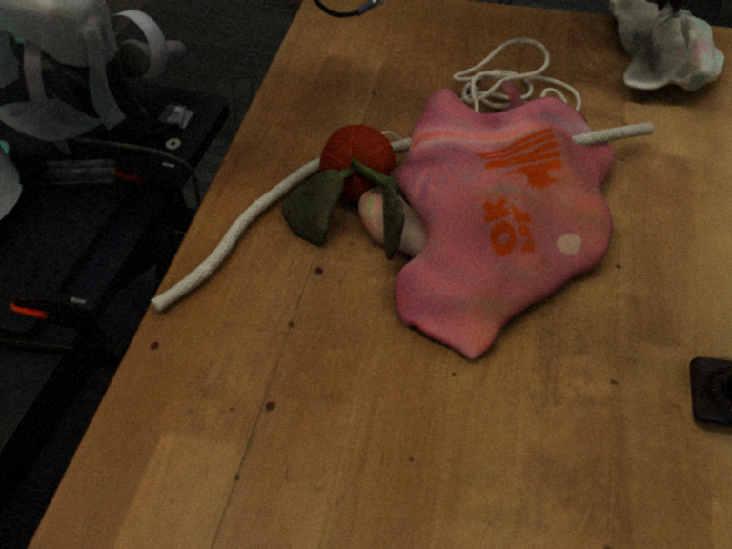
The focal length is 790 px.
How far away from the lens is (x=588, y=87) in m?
0.971

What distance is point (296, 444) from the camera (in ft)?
2.220

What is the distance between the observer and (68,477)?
0.666 meters

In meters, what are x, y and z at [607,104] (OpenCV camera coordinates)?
(0.293, -0.206, 0.949)

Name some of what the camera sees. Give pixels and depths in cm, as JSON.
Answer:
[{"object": "white cloth", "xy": [681, 41], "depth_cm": 91.0}, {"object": "plush fruit", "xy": [348, 152], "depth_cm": 80.7}, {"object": "thin white cord", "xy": [502, 74], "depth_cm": 95.8}, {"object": "white rope", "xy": [213, 258], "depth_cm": 79.6}]

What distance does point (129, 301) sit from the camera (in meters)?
1.885

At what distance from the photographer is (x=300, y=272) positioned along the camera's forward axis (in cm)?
79.8

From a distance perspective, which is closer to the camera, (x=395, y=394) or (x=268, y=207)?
(x=395, y=394)

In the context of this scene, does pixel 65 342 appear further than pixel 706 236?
Yes

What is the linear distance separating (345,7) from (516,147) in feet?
1.410

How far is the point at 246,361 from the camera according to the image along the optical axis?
73.2 cm

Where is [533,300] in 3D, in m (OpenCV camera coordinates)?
(0.158, 0.025, 0.742)

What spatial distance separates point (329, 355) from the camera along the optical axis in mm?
733

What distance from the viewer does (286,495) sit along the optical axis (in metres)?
0.648

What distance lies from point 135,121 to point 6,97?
0.233m

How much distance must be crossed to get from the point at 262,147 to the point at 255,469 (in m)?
0.405

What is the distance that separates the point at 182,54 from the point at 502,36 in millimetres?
450

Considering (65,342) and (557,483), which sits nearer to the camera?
(557,483)
